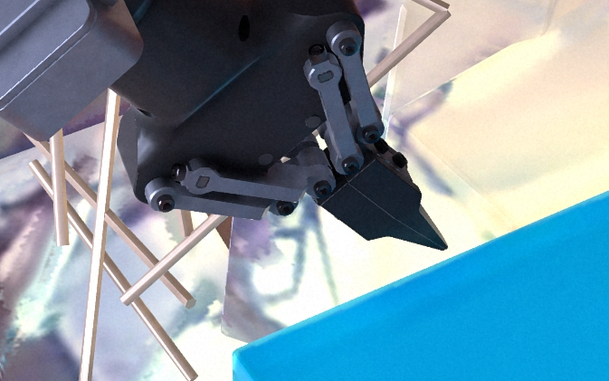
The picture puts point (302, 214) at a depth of 1.116m.
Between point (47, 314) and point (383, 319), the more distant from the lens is point (47, 314).
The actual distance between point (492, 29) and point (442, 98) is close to 0.032m.
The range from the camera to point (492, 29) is 1.088m.
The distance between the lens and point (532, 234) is 1.032m.
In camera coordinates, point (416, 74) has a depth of 1.094m.
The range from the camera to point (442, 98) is 1.078m.
